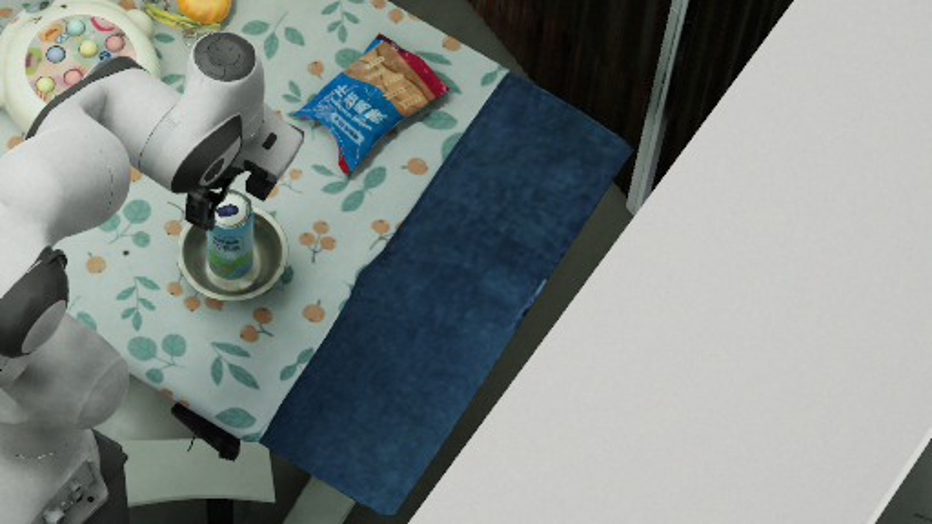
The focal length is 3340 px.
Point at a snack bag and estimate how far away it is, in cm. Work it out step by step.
Location: (361, 115)
Opposite edges: (333, 134), (419, 56)
Span in pixels = sqrt((419 - 333)^2 + (134 - 56)^2) = 116 px
True span: about 15.2 cm
Distance = focal length * true span / span in pixels = 3340 * 15.2 / 116 = 437.7 cm
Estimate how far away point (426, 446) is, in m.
4.017
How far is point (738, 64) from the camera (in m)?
4.204
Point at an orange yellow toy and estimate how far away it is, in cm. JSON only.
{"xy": [206, 8], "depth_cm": 423.0}
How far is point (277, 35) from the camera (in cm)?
425.6
